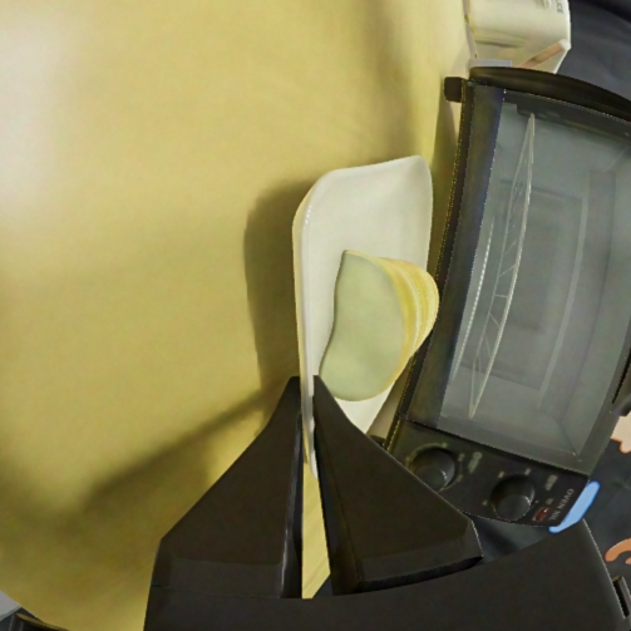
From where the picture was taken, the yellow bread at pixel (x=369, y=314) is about 109 millimetres away.
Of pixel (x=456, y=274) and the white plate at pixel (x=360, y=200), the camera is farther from pixel (x=456, y=274).
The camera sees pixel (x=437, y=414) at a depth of 226 millimetres.
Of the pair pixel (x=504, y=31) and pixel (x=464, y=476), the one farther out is pixel (x=504, y=31).
